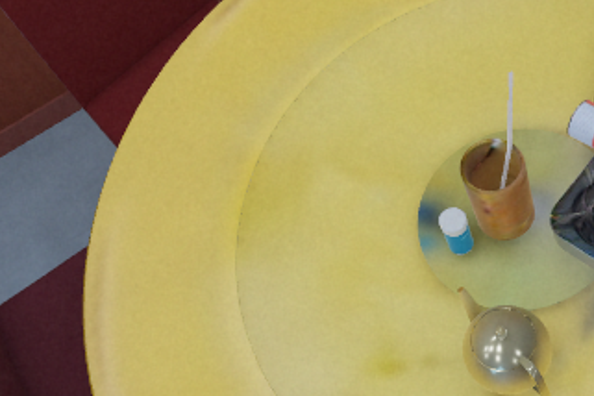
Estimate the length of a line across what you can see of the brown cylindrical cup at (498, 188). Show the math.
True size ~ 9.6 cm
Edges: (470, 198), (529, 178)
Size in pixels = sqrt((529 - 470)**2 + (198 - 178)**2) = 62 px
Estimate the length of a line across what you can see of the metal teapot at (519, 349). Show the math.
True size ~ 12.9 cm
Edges: (462, 356), (551, 346)
Size in pixels = sqrt((551 - 462)**2 + (356 - 346)**2) = 90 px
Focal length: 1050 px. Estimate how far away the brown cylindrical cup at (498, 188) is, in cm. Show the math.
Depth = focal length * true size / size in pixels = 1050 * 9.6 / 62 = 162.6 cm
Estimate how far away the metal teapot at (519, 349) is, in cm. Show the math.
Depth = focal length * true size / size in pixels = 1050 * 12.9 / 90 = 150.5 cm
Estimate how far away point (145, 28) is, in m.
2.52
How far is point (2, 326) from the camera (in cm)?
227.6
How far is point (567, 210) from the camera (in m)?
1.64
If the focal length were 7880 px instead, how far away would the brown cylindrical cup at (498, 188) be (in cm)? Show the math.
Depth = focal length * true size / size in pixels = 7880 * 9.6 / 62 = 1220.1 cm
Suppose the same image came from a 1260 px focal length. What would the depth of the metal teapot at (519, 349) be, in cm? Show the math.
Depth = focal length * true size / size in pixels = 1260 * 12.9 / 90 = 180.6 cm
